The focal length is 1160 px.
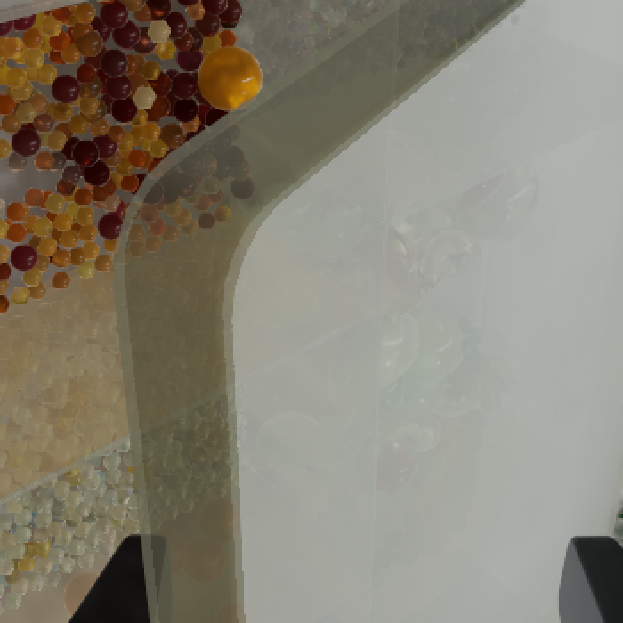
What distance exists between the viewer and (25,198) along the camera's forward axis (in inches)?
6.06

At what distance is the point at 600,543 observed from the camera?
0.114 meters

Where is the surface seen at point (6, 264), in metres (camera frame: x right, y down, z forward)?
(-0.042, -0.006, 0.156)

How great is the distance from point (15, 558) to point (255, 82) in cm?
8.5

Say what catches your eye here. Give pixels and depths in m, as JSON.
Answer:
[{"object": "large amber bead", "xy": [221, 88], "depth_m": 0.156}]

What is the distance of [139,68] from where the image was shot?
0.514 feet

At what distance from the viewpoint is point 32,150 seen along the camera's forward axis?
148 millimetres

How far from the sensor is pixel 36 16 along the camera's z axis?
0.471 ft

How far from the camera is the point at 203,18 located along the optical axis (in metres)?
0.158

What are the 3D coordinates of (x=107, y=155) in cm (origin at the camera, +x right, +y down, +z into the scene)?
(-2.8, -2.1, 15.7)

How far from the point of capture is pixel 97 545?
7.80 inches

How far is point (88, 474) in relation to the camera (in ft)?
0.610
